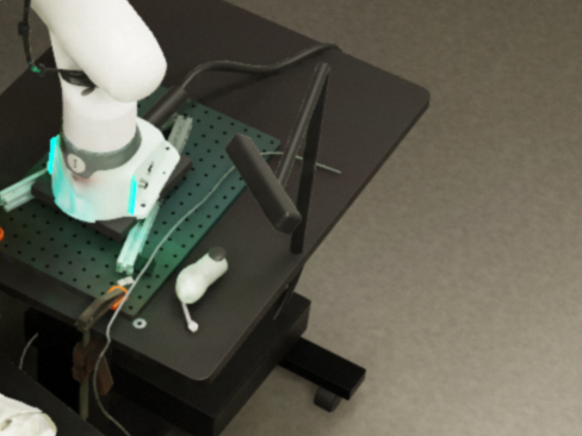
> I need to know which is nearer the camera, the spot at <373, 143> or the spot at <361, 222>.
The spot at <373, 143> sits closer.
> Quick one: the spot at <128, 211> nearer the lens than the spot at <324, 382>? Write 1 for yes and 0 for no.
1
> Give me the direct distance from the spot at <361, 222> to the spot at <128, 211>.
I get 1.31 metres.
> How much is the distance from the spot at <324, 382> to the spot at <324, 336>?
It comes to 0.20 metres.
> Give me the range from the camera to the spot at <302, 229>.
It's 2.95 metres away.
